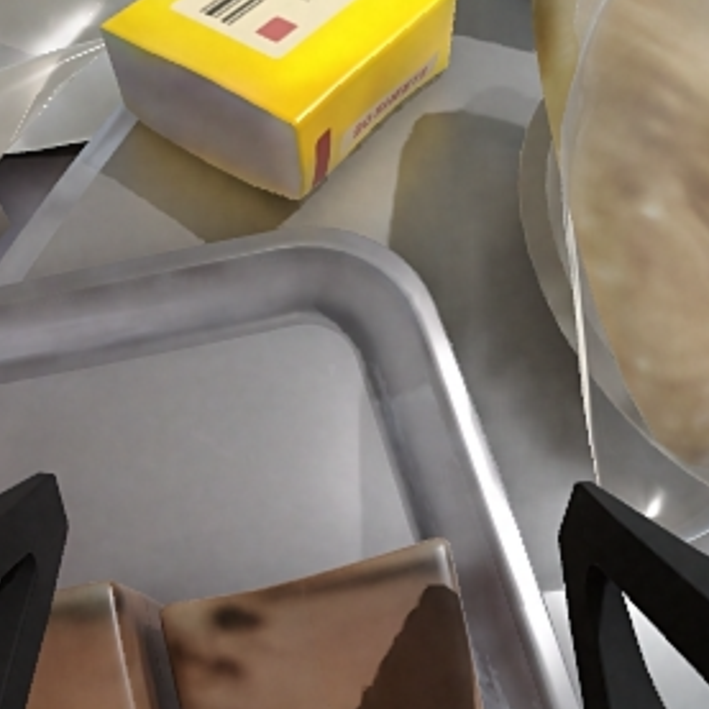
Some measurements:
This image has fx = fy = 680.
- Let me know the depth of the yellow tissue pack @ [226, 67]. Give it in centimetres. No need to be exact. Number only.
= 20
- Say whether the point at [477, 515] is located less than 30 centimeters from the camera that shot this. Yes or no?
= yes
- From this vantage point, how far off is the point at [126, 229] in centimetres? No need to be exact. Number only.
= 23
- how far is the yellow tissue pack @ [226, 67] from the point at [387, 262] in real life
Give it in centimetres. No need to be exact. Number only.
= 8
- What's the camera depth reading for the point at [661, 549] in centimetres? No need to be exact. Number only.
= 8
